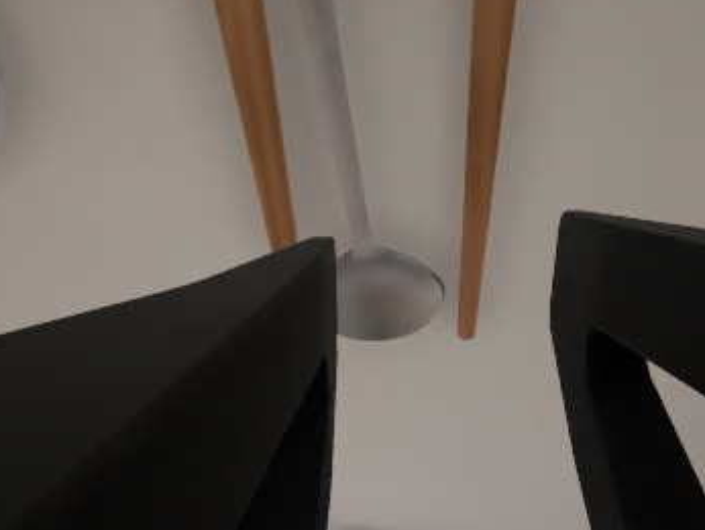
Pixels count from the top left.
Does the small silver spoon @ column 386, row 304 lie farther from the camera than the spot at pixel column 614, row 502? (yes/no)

Yes.

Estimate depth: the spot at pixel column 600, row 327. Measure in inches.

About 2.6 in.

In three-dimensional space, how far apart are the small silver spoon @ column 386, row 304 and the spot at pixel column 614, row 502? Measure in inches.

About 4.8 in.

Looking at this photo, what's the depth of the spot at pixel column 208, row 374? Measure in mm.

About 31 mm.

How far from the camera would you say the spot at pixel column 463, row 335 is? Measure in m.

About 0.189 m.

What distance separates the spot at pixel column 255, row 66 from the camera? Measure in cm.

About 12.4 cm.

